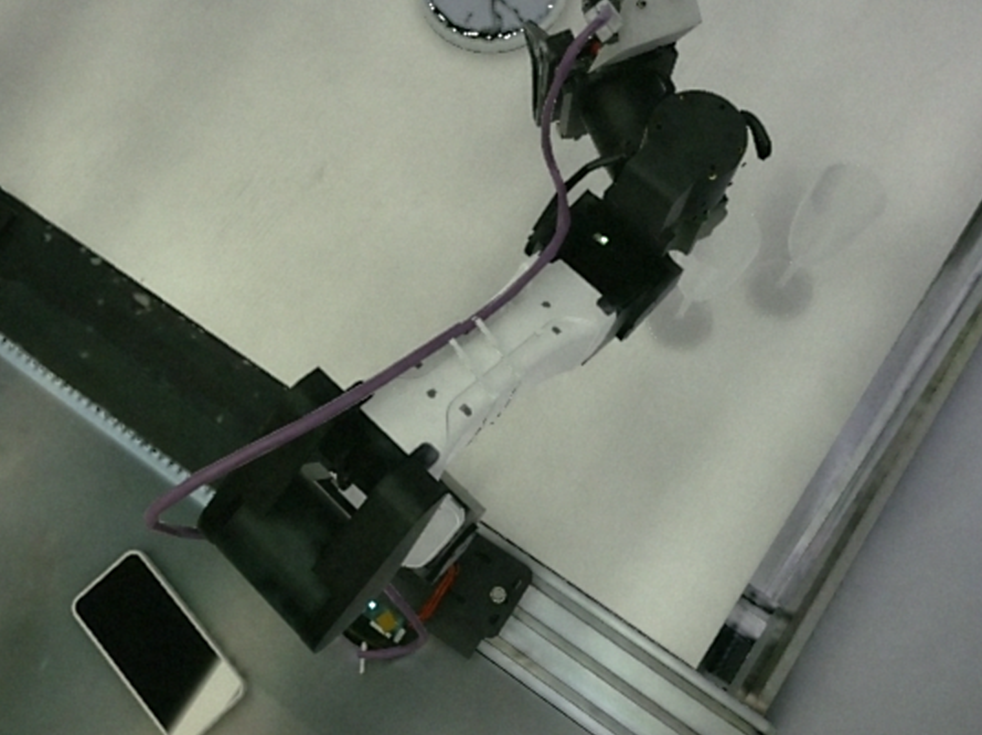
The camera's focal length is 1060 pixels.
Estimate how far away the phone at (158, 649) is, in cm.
92.3
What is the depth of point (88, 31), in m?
1.10
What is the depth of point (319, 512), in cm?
54.4
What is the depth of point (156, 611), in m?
0.91
